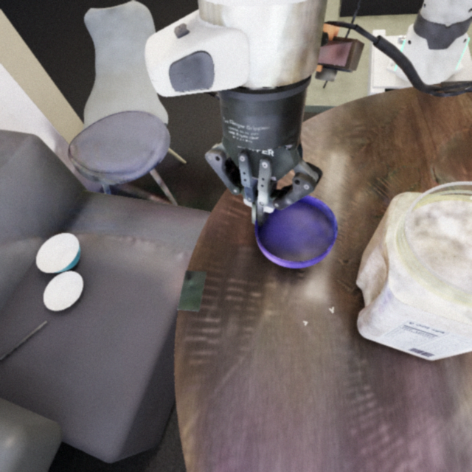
<question>The white teal bowl at (62,251) — how wide is it in reality?
A: 1.6ft B: 1.0ft C: 0.6ft</question>
<answer>C: 0.6ft</answer>
<question>Which is further off, the chair or the white teal bowl at (62,251)?
A: the chair B: the white teal bowl</question>
<answer>A: the chair</answer>
